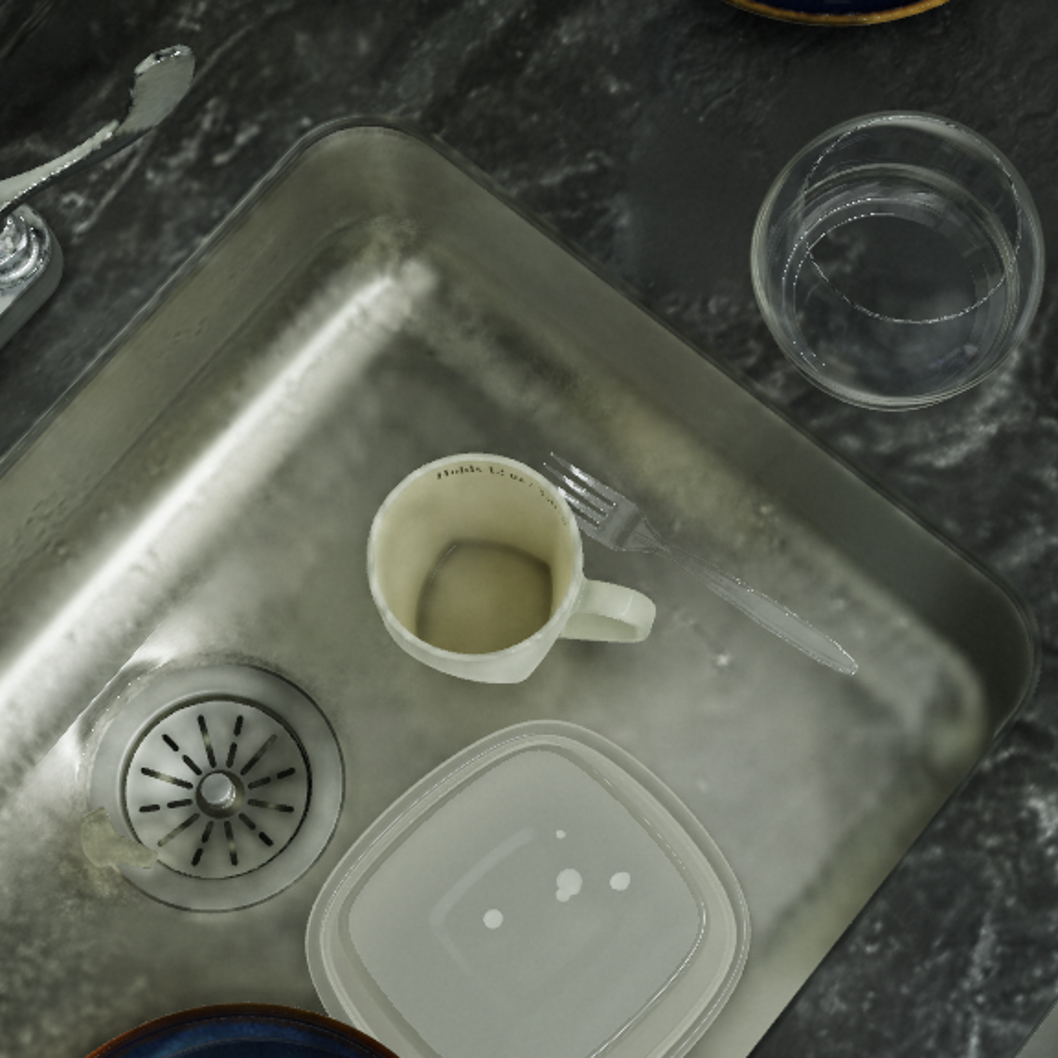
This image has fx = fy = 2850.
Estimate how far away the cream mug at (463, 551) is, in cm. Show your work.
True size ≈ 9.8 cm
Edge pixels: (403, 479), (548, 651)
Size in the image = √((548 − 403)² + (651 − 479)²) = 225 px
Depth = focal length × true size ÷ size in the image = 2850 × 9.8 ÷ 225 = 124.1 cm
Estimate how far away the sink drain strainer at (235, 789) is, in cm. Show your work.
True size ≈ 8.3 cm
Edge pixels: (124, 789), (308, 789)
Size in the image = 308 − 124 = 184 px
Depth = focal length × true size ÷ size in the image = 2850 × 8.3 ÷ 184 = 128.6 cm
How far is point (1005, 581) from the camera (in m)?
1.21
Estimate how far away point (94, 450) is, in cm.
126.0
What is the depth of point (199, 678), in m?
1.32
